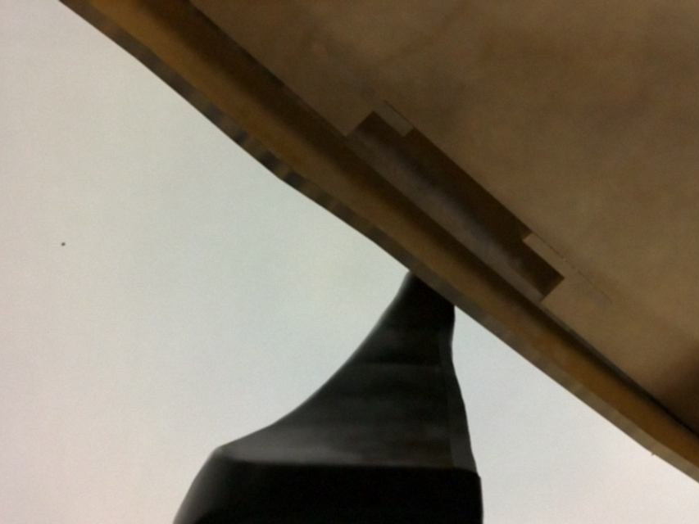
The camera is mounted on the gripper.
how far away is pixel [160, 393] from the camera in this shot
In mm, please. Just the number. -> 238
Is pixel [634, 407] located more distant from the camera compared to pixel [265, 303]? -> No.
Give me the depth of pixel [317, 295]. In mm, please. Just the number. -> 225
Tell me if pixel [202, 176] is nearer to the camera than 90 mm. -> No.
